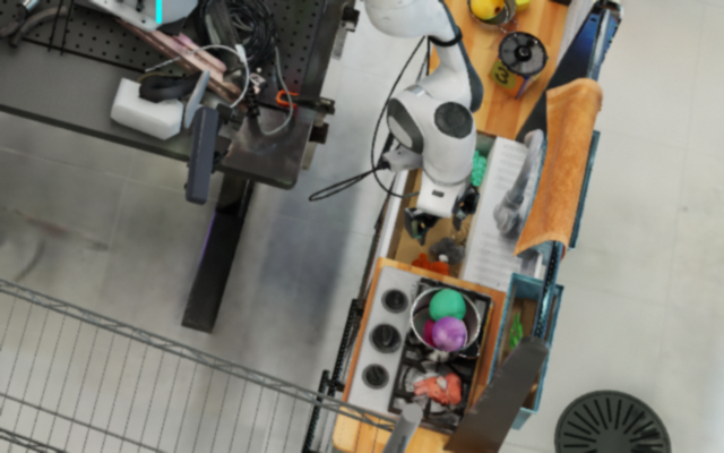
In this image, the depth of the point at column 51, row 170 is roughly 5.14 m.
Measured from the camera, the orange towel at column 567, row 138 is 4.13 m away.
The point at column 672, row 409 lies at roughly 5.14 m from the camera.
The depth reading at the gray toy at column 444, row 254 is 4.65 m.
